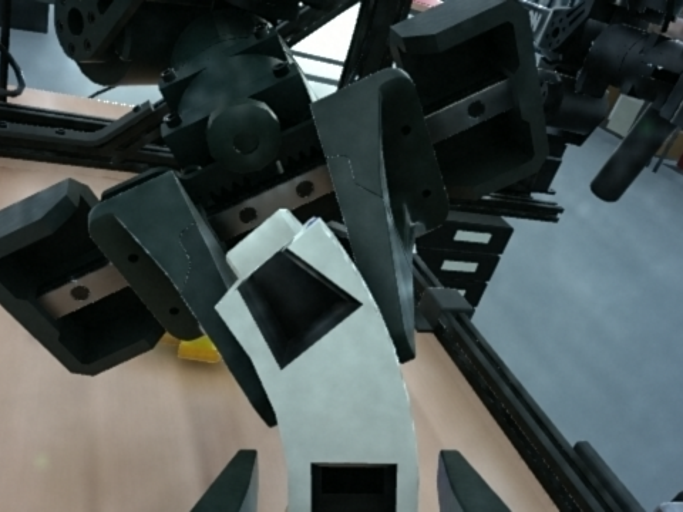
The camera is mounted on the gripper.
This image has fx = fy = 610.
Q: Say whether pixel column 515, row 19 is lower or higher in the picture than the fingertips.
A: Higher.
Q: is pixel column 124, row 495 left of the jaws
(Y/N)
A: Y.
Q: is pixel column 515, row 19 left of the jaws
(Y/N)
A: N.
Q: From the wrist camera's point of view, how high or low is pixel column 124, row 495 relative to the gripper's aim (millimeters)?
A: 98 millimeters down.
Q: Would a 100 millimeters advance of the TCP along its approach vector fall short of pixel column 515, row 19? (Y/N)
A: N.
